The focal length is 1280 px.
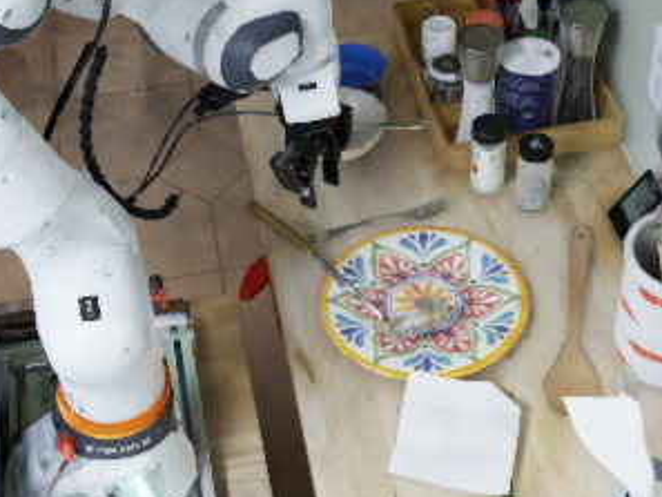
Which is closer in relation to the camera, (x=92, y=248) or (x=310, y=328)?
(x=92, y=248)

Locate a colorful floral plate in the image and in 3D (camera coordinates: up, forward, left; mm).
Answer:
[473, 295], at (-61, 1666, -186)

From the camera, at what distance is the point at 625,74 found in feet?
5.952

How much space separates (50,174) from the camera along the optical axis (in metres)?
1.157

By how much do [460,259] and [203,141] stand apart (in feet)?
5.711

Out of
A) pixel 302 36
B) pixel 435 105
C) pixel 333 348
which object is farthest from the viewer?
pixel 435 105

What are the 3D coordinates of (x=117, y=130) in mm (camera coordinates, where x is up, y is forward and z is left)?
(308, 3400, 559)

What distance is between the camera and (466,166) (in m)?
1.837

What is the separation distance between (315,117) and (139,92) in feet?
6.995

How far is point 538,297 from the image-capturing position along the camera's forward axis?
1666mm

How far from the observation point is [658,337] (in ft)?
4.869

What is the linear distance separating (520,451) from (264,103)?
0.743m

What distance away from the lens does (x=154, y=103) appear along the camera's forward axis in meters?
3.470

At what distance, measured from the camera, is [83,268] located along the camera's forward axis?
1.212m

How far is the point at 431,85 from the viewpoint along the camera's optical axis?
6.180ft

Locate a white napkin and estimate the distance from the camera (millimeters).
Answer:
(451,424), 1524 millimeters

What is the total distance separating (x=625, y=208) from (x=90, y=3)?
2.720 feet

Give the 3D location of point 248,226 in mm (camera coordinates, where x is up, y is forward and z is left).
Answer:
(53, 3116, 199)
